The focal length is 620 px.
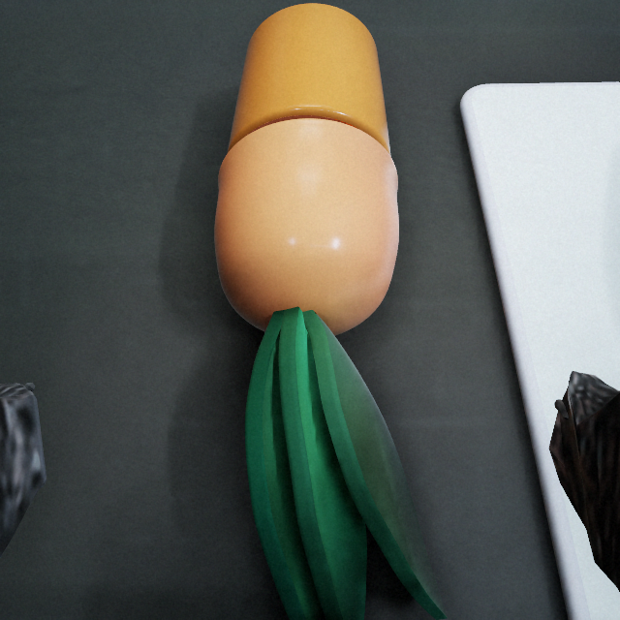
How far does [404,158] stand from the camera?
171 mm

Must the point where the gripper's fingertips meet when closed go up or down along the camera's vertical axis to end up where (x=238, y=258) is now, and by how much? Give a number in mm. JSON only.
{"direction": "up", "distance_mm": 22}

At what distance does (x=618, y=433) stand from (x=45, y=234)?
5.60 inches

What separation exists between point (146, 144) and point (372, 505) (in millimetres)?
124

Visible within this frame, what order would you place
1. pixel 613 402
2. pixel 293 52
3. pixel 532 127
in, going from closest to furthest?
pixel 613 402 < pixel 293 52 < pixel 532 127

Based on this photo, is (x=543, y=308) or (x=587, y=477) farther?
(x=543, y=308)

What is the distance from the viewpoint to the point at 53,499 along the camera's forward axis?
12.2 cm

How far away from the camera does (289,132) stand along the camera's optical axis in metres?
0.12

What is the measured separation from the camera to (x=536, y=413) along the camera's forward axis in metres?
0.12

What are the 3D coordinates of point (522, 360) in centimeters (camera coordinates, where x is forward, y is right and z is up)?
(13.2, 4.6, -1.1)

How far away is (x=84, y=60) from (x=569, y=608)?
0.649ft

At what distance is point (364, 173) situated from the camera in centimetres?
11.9

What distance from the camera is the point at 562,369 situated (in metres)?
0.13

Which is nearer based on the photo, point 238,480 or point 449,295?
point 238,480

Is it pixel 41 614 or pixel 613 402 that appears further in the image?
pixel 41 614

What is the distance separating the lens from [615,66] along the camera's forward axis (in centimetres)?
19.1

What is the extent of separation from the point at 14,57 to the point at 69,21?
0.02m

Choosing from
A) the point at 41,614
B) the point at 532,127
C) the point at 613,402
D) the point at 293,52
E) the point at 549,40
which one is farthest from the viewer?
the point at 549,40

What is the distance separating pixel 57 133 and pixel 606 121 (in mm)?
156

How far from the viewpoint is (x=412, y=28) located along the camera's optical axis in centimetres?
20.4

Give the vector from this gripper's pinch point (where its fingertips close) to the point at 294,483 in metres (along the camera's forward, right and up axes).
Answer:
(0.019, -0.001, -0.015)

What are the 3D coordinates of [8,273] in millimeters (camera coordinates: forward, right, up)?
(152, -74, 9)

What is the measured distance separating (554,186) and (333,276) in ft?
0.26

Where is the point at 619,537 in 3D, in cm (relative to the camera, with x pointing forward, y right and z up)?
(6.2, 3.1, -2.3)

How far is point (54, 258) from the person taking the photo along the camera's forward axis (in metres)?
0.15

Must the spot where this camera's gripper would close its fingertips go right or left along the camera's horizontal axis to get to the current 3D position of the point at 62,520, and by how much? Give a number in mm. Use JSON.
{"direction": "left", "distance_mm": 46}

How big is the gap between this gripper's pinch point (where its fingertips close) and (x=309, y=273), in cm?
3.9
